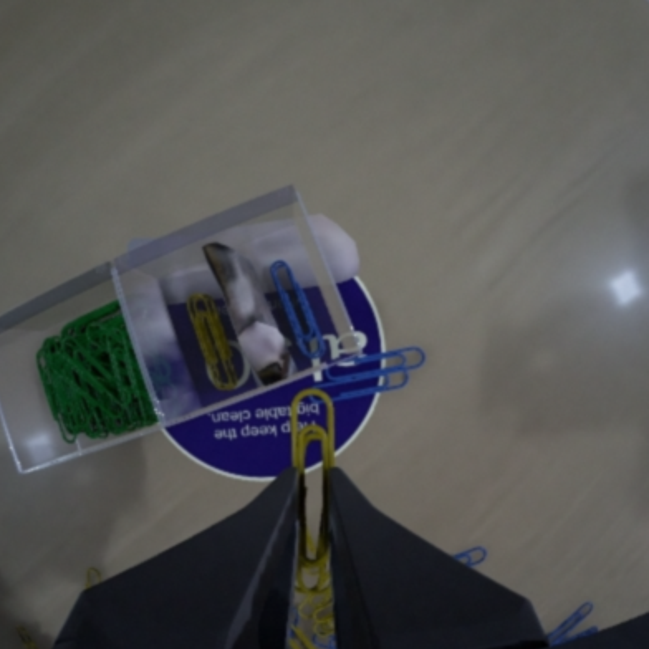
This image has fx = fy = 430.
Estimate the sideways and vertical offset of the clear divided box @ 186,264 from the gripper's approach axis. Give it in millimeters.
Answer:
left: 67 millimeters / up: 43 millimeters
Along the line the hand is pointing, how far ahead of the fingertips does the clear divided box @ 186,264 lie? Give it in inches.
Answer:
4.5 inches
